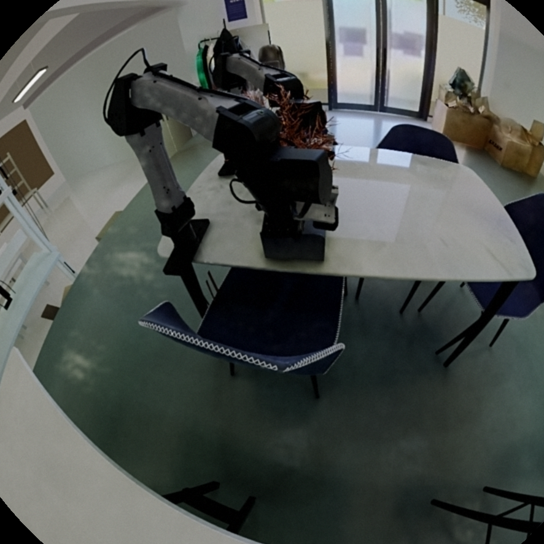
What is the true 3D distance from the reddish-brown artificial plant @ 289,138 to the blue chair @ 273,305?
Answer: 561 mm
What's the camera's distance to the reddish-brown artificial plant @ 289,138?
Answer: 432 mm
Range to the blue chair @ 273,305?
Answer: 846 mm
Which is more close to camera, the surface at 120,270 or the surface at 208,118?
Answer: The surface at 208,118
farther from camera: the surface at 158,201 or the surface at 141,121?
Answer: The surface at 158,201
